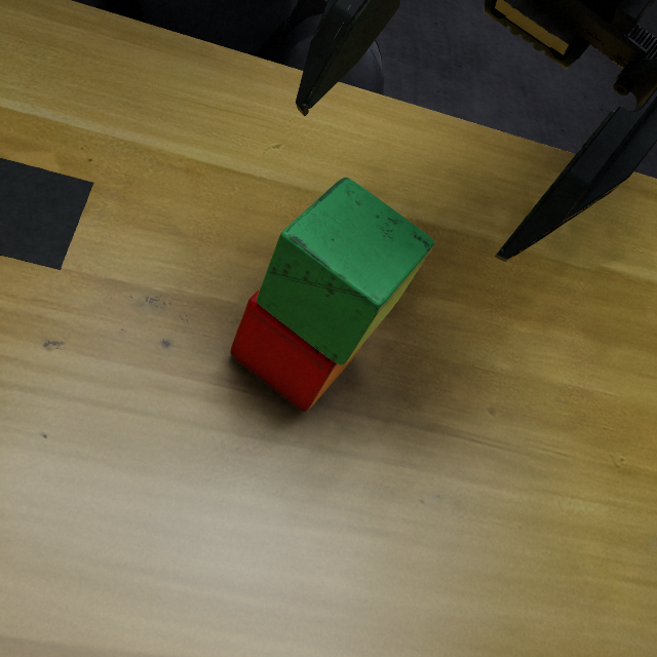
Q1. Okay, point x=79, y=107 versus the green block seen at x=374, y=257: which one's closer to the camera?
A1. The green block seen at x=374, y=257

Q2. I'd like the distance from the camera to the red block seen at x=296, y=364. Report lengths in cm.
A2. Around 26.7 cm

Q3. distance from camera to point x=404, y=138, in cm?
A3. Around 40.1 cm

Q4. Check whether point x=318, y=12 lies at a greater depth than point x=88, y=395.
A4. Yes

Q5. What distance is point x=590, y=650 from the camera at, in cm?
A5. Around 26.9 cm

